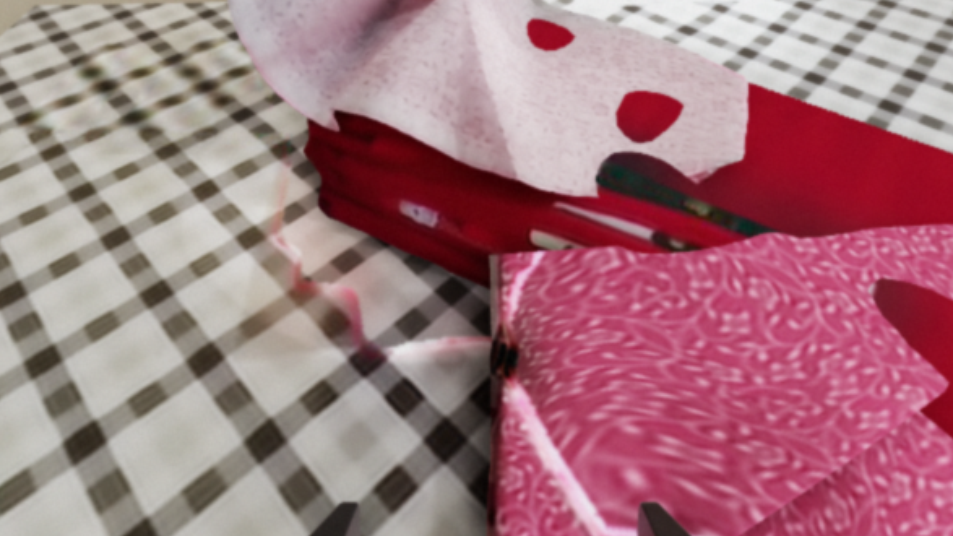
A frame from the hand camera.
Horizontally, the spot at pixel column 379, row 405 is offset from the gripper to the left.
Aiming the end effector at the spot at pixel column 713, row 333 requires, in the camera image, a move up.
For the fingers to line up with the spot at pixel column 445, row 406, the hand should shift 0.7 inches left.
In the gripper's forward direction, the gap from the tips to the spot at pixel column 713, row 333 measures 2.2 inches.
